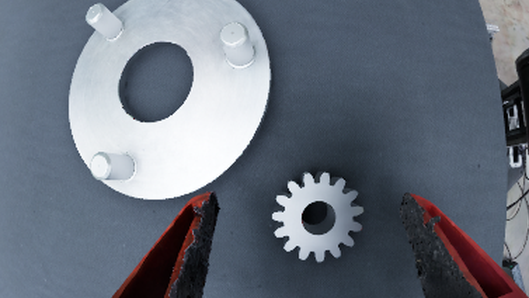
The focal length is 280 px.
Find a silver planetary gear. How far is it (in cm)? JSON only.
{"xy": [317, 234], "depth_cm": 12.2}
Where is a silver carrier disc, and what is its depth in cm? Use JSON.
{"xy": [149, 170], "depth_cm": 14.7}
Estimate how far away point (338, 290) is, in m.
0.14
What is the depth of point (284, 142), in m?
0.15
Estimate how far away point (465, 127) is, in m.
0.15
